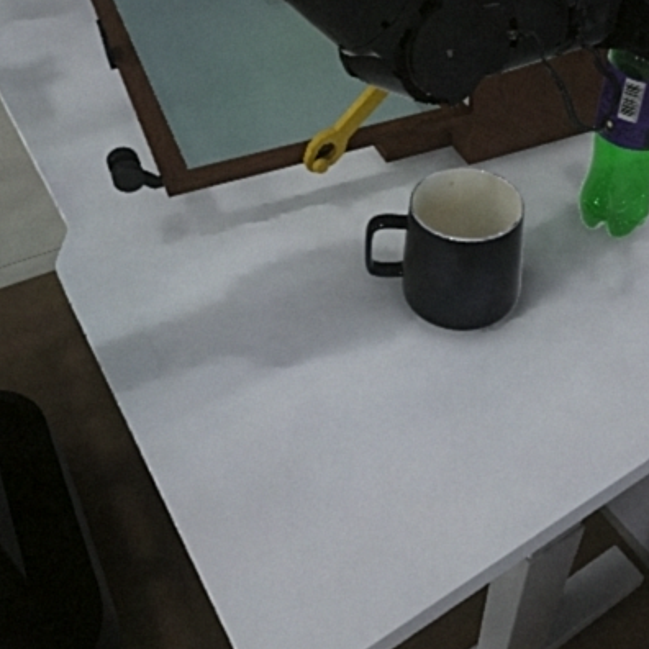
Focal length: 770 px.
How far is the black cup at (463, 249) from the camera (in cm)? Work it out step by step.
Real span ≈ 11.6 cm
Endpoints: (363, 249), (522, 249)
Span in the image = 522 - 363 = 159 px
Depth = focal length × real span / span in the image = 770 × 11.6 / 159 = 56.2 cm
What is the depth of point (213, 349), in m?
0.567
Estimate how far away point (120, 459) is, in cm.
129.2
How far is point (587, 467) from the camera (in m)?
0.504
